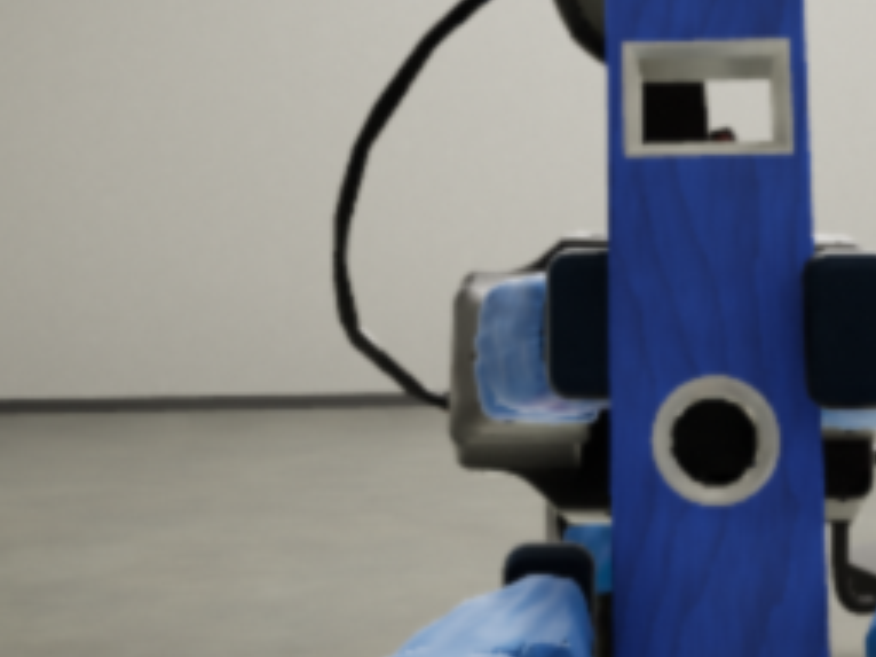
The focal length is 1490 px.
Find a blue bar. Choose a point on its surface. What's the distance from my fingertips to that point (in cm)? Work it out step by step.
Where the fingertips would meet: pixel (688, 615), depth: about 17.1 cm
Blue bar: pixel (726, 5), depth: about 18.0 cm
Ahead = object depth - fingertip depth = 18.0 - 17.1 = 0.9 cm
Right of the fingertips: about 0.5 cm
Down from the fingertips: about -7.1 cm
Total distance = sqrt(ahead^2 + right^2 + down^2) = sqrt(0.9^2 + 0.5^2 + (-7.1)^2) = 7.2 cm
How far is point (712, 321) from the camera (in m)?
0.17
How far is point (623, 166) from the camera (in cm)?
17.6
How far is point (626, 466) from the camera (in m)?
0.17
